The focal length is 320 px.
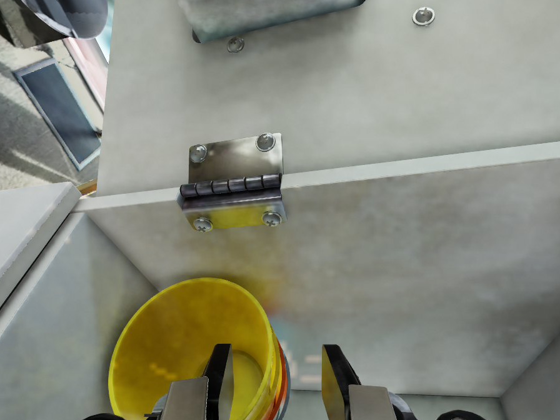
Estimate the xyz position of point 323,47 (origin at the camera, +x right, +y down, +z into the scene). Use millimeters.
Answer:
(20, -74, 149)

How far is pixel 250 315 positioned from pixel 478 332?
14.3 centimetres

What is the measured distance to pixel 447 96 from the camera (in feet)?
0.43

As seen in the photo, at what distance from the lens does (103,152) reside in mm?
165

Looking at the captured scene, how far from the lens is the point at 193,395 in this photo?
7.6 cm

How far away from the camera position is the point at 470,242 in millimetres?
141

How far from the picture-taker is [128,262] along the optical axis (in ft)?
0.57

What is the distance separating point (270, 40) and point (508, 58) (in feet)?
0.33

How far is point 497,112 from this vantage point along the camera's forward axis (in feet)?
0.41

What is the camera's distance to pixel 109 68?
178 mm

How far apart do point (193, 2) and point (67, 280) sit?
0.14 m

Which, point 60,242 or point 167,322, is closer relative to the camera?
point 60,242

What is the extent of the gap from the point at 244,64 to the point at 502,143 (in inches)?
4.57

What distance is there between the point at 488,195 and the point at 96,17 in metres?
1.48

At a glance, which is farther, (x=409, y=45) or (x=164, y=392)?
(x=164, y=392)

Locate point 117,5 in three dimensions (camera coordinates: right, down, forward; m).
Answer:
(-0.095, -0.120, 0.188)

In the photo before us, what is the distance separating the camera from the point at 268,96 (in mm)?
150

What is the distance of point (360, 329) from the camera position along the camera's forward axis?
21.2cm

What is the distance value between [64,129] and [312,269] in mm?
1641

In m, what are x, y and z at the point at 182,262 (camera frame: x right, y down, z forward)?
(-0.053, 0.028, 0.172)

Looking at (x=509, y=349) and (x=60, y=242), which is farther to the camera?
(x=509, y=349)

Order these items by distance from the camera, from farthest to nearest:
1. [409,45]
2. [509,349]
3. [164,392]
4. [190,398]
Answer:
[509,349]
[164,392]
[409,45]
[190,398]

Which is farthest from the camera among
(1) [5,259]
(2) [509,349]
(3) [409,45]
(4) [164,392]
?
(2) [509,349]
